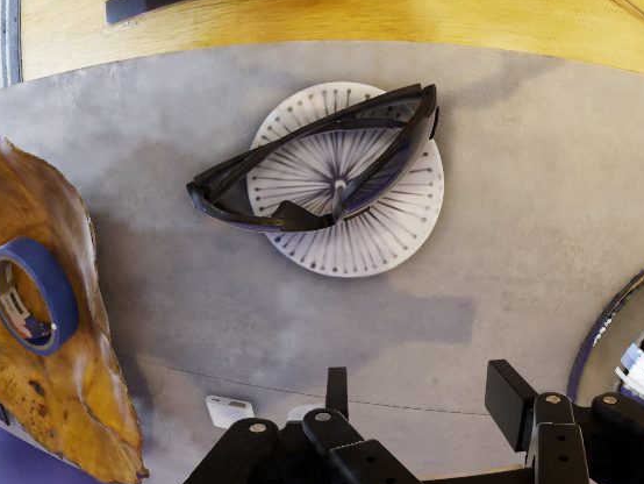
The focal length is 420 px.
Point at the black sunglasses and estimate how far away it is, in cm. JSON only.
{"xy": [392, 171], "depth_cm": 17.6}
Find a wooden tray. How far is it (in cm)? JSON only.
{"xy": [72, 410], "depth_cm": 31.1}
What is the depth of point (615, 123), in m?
0.183
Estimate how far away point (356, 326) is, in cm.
25.1
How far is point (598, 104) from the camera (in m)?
0.181
